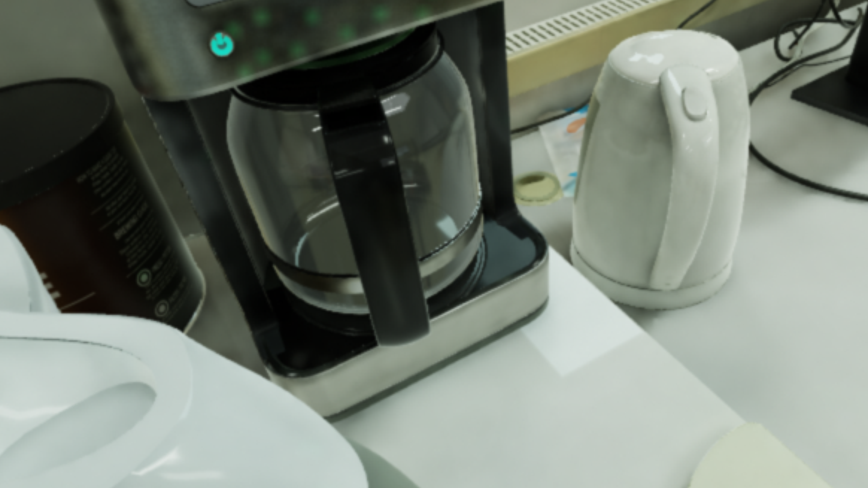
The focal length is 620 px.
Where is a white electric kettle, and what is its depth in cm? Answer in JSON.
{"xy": [656, 96], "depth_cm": 48.9}
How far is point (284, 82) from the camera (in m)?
0.303
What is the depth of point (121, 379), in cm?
7.7
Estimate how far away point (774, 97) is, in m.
0.878
